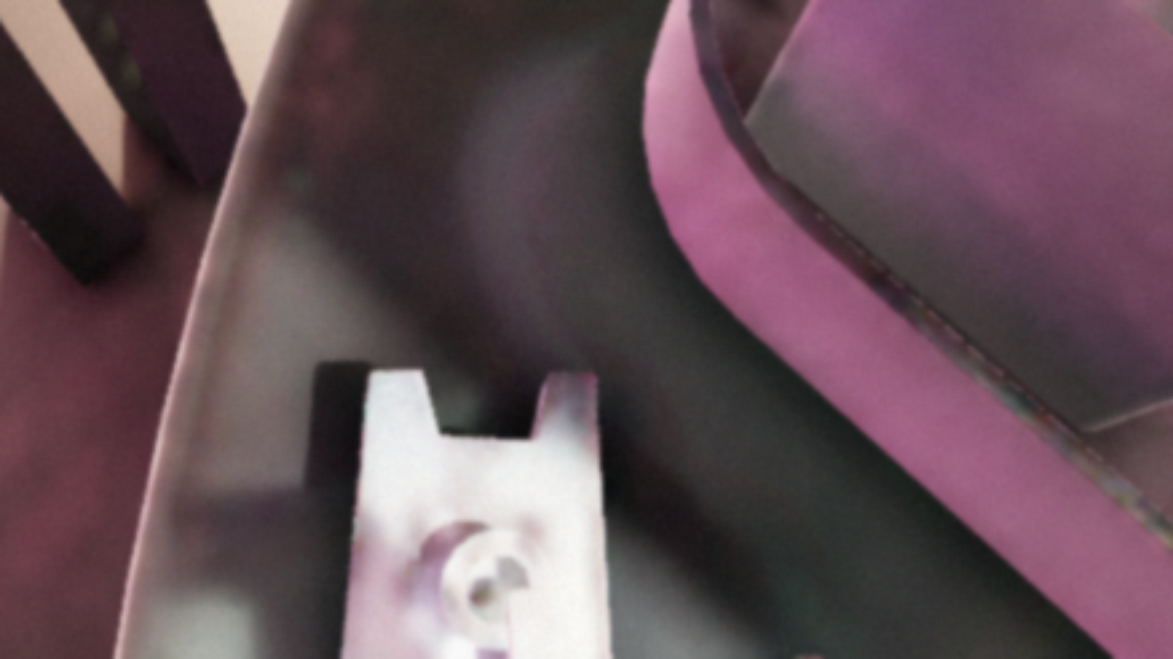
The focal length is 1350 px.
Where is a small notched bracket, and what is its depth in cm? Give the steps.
Pixel: (504, 582)
Edge pixels: (356, 514), (601, 514)
Span in pixels = 601 - 356 = 245 px
Physical span ≈ 2.7 cm
Depth = focal length · physical span / span in pixels = 1350 · 2.7 / 245 = 14.9 cm
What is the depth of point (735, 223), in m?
0.144
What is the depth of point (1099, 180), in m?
0.123
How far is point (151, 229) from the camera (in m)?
0.862
